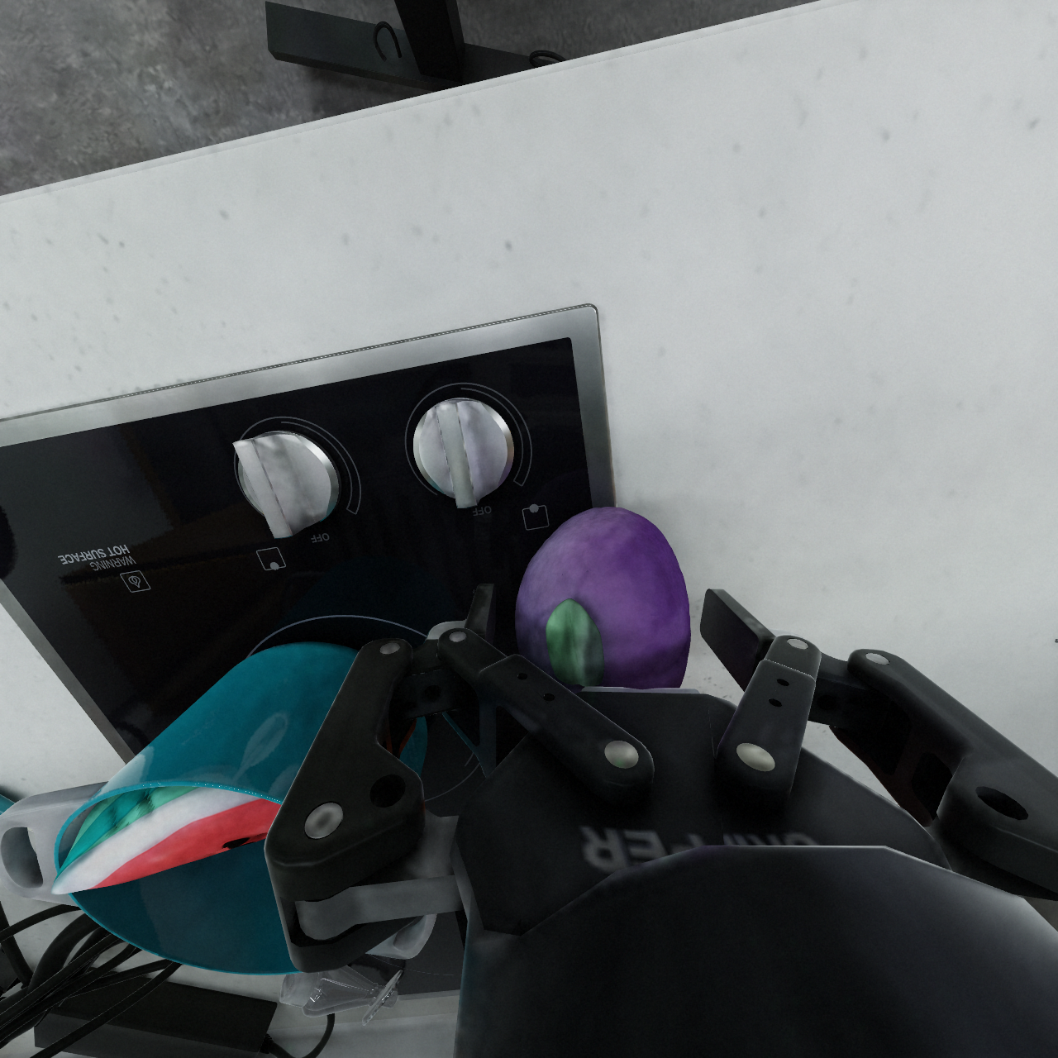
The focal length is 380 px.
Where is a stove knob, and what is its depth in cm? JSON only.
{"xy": [281, 471], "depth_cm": 15.1}
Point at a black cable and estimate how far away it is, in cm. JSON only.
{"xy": [79, 960], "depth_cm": 23.1}
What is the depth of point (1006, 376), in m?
0.155
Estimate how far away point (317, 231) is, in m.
0.137
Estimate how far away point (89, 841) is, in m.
0.121
